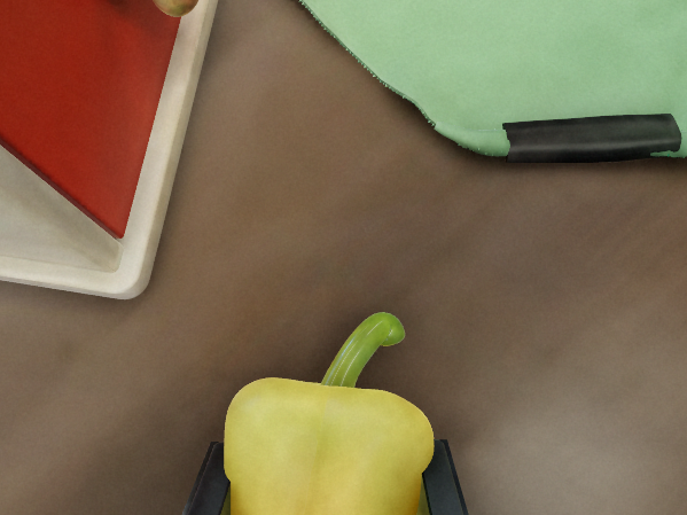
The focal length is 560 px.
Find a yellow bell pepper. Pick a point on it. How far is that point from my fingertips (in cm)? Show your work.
Where the fingertips would meet: pixel (330, 477), depth ≈ 12.9 cm
Yellow bell pepper: pixel (303, 461), depth ≈ 10.6 cm
Forward = object depth - fingertip depth = 10.6 - 12.9 = -2.3 cm
Right of the fingertips ≈ -0.4 cm
Down from the fingertips ≈ -1.0 cm
Total distance = √(forward² + right² + down²) = √((-2.3)² + (-0.4)² + (-1.0)²) = 2.5 cm
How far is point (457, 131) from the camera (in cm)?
17.4
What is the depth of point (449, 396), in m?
0.160
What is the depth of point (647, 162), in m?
0.176
